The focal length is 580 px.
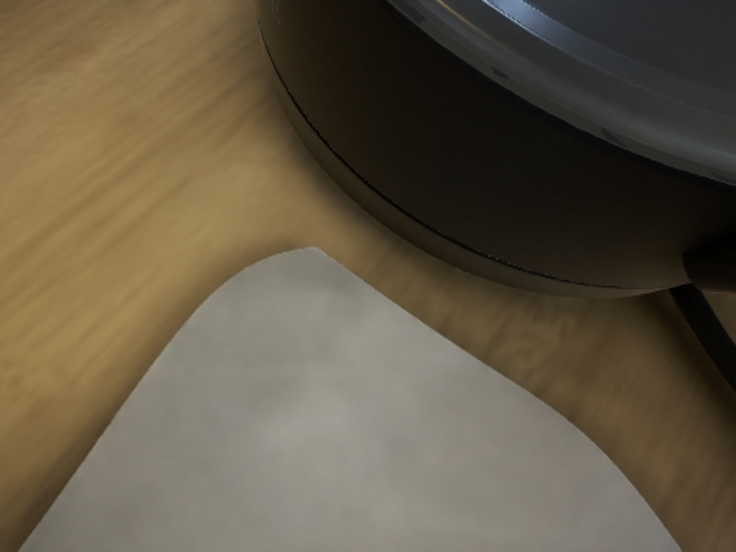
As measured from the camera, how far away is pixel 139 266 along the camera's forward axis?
0.109m

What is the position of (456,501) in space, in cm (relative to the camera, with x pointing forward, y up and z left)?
(9.2, -3.5, -1.4)

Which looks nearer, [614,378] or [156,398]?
[156,398]

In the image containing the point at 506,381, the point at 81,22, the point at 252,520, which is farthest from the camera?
the point at 81,22

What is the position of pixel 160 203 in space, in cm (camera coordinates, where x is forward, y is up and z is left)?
(11.5, 1.5, 4.2)

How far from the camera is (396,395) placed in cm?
10.2

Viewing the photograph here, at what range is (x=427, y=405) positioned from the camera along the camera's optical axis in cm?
10.2

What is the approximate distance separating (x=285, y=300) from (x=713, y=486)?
9.3 cm

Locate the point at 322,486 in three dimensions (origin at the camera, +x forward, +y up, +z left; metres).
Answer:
(0.091, -0.033, 0.007)

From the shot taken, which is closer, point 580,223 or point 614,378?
point 580,223

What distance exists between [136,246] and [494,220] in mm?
67

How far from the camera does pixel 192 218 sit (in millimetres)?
116

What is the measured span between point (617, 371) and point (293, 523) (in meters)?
0.076

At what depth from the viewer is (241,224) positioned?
0.118 meters

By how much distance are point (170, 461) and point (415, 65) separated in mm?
70

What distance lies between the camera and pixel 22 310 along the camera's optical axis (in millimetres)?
101

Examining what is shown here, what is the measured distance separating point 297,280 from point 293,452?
3.3cm

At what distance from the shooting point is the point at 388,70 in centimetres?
8.3

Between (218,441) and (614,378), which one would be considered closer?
(218,441)

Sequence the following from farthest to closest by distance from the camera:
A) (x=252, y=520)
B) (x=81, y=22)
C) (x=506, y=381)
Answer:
(x=81, y=22), (x=506, y=381), (x=252, y=520)

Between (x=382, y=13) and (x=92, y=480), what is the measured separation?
8.0 cm

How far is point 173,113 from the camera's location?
0.124m

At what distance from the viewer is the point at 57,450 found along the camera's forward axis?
0.094m
